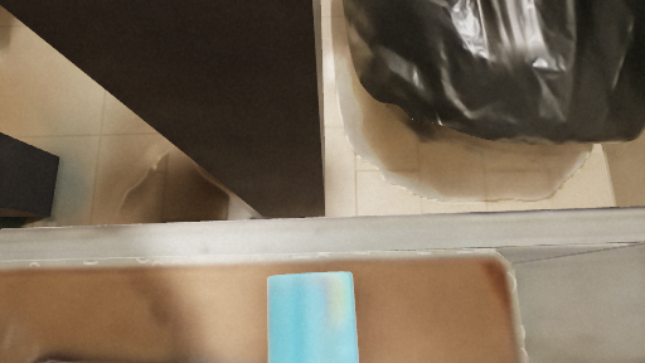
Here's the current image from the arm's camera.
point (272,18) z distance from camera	18.1 cm.
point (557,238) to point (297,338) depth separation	2.7 cm.
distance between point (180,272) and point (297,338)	4.2 cm.
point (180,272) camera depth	10.5 cm.
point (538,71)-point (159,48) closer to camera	Point (159,48).
